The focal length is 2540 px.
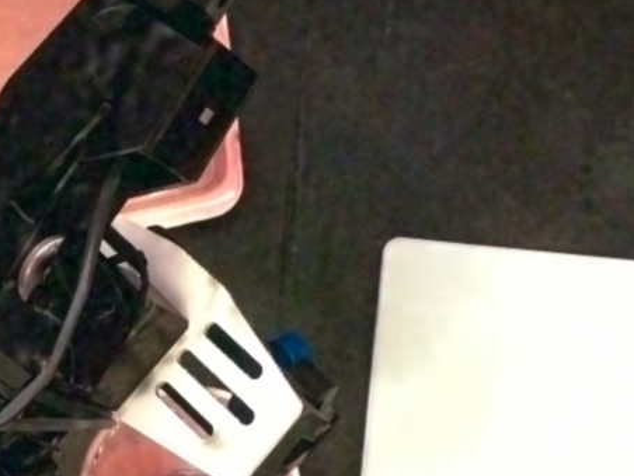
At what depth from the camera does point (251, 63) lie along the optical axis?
1.288m

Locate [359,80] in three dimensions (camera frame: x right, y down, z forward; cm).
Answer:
(2.2, -8.0, 128.6)

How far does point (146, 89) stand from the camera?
2.847 feet

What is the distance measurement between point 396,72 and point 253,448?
37.1 cm

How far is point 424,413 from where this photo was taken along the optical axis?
122.0cm

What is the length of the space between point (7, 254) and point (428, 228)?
0.418m

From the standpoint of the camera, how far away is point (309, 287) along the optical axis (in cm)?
124.7

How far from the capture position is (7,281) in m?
0.873

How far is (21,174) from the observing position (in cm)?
87.8

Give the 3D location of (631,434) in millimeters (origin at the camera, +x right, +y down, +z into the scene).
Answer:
(151, 94, 1217)

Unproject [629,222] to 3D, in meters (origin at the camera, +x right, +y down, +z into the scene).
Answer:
(0.155, -0.008, 1.261)

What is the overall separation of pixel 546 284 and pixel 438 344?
6.2 cm

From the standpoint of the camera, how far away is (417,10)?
1.300 m

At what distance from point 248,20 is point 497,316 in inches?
7.96

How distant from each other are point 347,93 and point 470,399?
173 millimetres

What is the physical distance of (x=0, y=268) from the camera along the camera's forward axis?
87.3 cm

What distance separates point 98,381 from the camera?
0.933 m
